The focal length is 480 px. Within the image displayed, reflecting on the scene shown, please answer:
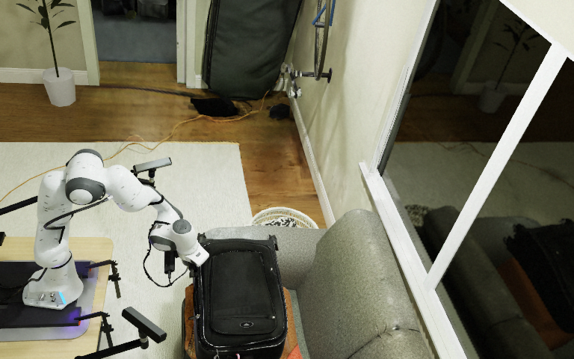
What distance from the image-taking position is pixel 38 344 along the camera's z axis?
6.023 ft

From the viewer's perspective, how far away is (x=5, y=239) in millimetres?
2161

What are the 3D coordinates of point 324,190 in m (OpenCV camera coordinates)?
(0.284, 0.082, 3.606)

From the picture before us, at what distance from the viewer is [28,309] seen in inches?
74.78

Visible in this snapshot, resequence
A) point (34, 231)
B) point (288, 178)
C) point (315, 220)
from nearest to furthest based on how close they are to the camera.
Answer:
1. point (34, 231)
2. point (315, 220)
3. point (288, 178)

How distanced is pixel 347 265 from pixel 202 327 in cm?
71.5

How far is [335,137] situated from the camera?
3.349 m

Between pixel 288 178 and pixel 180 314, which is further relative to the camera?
pixel 288 178

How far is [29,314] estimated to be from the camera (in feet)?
6.180

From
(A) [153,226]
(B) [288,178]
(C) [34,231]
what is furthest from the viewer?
(B) [288,178]

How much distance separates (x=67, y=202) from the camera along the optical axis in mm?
1622

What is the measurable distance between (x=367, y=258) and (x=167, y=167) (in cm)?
211.0

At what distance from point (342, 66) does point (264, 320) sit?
1890 mm

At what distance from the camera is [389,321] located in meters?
1.916

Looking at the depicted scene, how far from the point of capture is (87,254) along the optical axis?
7.133 feet

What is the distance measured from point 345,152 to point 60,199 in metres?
1.950

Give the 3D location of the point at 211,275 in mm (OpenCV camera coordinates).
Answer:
(-317, 405, 2021)

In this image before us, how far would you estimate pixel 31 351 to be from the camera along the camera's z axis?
5.946ft

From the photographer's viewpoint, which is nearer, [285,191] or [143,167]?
[143,167]

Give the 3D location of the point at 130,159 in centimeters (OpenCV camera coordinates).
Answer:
(-122.6, -15.5, 375.3)

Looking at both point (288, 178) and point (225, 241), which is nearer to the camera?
point (225, 241)

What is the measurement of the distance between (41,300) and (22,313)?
0.088 m

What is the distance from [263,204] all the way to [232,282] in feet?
5.337
